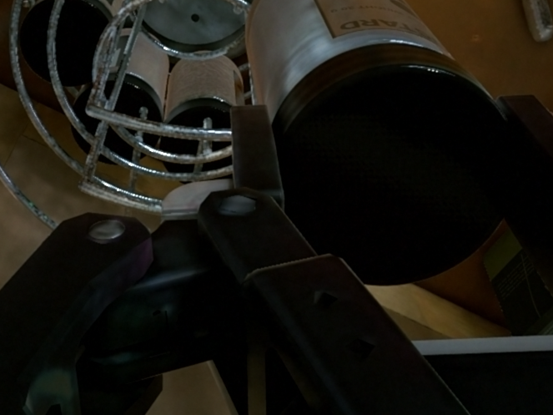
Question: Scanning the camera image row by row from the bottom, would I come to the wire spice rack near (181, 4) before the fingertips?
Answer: No.

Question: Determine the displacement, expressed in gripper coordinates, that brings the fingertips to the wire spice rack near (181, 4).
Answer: 5.1 cm left, 6.5 cm down, 32.6 cm forward.

